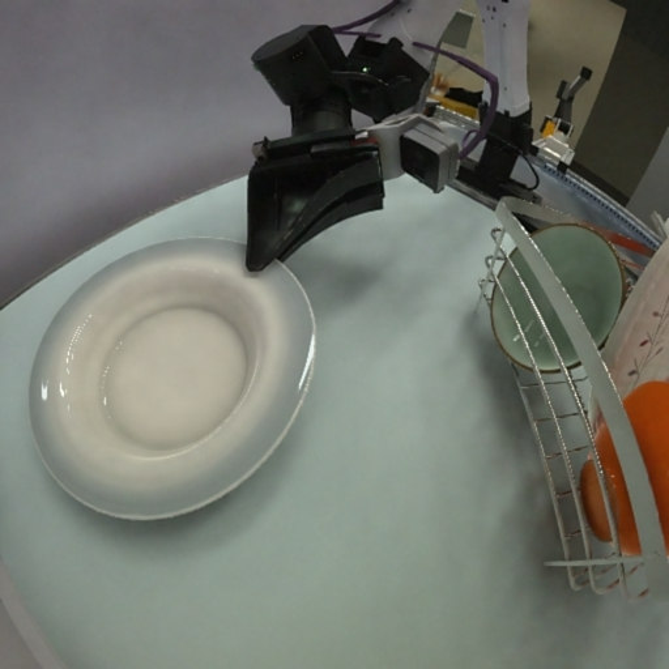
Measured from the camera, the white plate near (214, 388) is 0.208m away.
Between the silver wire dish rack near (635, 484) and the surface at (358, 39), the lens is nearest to the silver wire dish rack near (635, 484).
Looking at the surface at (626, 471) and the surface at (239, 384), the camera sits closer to the surface at (626, 471).
